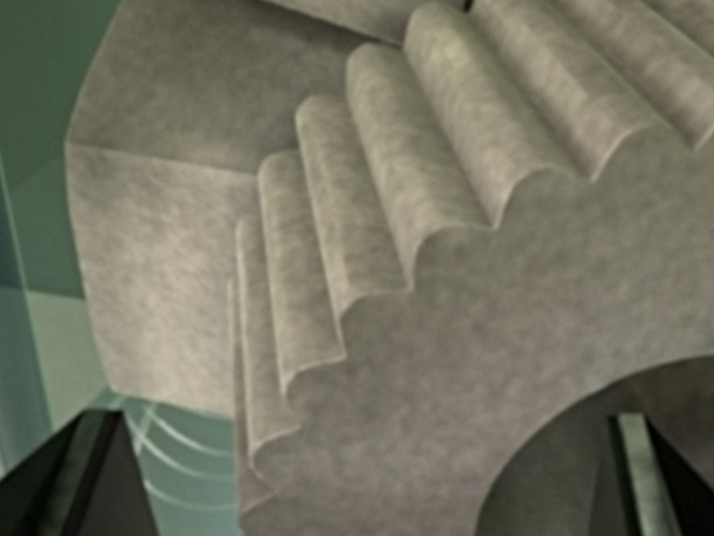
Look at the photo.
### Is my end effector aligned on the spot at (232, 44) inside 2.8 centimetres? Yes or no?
No.

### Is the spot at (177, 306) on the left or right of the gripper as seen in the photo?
It's left for the spot at (177, 306).

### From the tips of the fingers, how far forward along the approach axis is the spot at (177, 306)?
It's 4.4 centimetres.

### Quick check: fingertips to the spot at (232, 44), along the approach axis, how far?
The spot at (232, 44) is 6.4 centimetres ahead.

